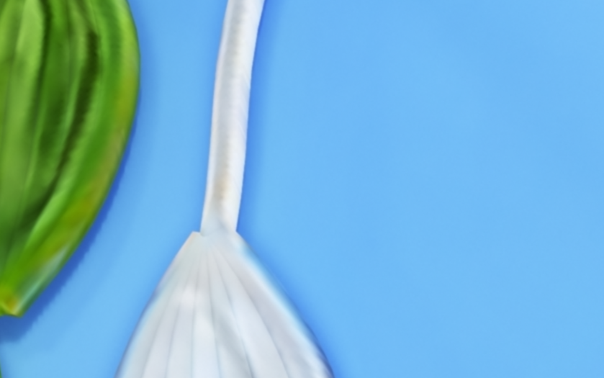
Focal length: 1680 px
Judging from the image, how far is the spot at pixel (111, 176) from the green leaf at (14, 100)?

about 24 mm

The spot at pixel (489, 322) nearer to the lens than the spot at pixel (168, 43)? Write 1 for yes and 0 for no.

1

Compute the depth of the green leaf at (14, 100) in camera coordinates.

about 292 mm

Distance of the spot at pixel (111, 176) from the lens?

about 284 mm

The spot at pixel (517, 294) and the spot at pixel (489, 322): distance?

about 6 mm

